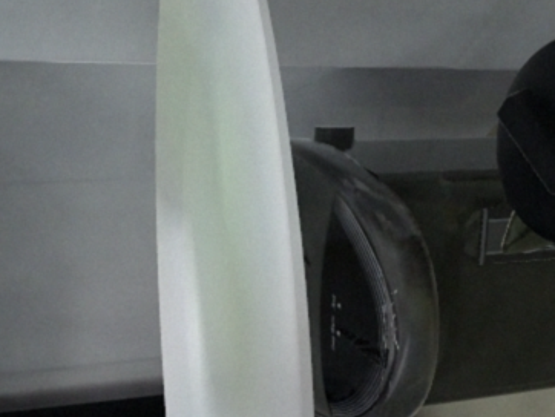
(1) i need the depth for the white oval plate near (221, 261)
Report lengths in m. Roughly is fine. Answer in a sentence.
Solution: The white oval plate near (221, 261) is at a depth of 0.21 metres.
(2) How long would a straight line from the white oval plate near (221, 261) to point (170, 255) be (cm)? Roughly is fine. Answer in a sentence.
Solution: A string stretched from the white oval plate near (221, 261) to point (170, 255) would measure 14 centimetres.
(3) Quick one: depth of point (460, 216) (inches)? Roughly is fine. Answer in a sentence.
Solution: The range from the camera to point (460, 216) is 18 inches.
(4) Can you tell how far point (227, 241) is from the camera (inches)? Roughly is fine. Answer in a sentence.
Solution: The range from the camera to point (227, 241) is 8 inches.
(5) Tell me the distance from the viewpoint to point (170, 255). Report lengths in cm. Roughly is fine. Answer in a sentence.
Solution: Point (170, 255) is at a depth of 34 centimetres.
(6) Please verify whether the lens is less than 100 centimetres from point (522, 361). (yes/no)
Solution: Yes
